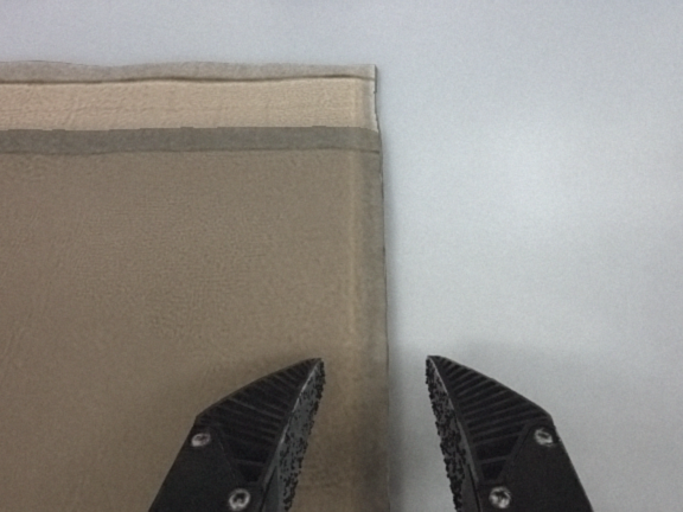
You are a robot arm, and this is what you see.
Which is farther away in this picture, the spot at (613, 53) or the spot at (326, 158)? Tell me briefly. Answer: The spot at (613, 53) is the more distant one.
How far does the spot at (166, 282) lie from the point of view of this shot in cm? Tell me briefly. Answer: Close to 21.7 centimeters.
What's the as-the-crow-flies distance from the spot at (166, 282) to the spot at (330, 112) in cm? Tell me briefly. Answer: Somewhere around 12.8 centimeters.
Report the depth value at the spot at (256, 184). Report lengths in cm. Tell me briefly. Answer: The camera is 24.0 centimeters from the spot at (256, 184).
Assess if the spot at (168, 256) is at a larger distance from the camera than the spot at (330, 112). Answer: no
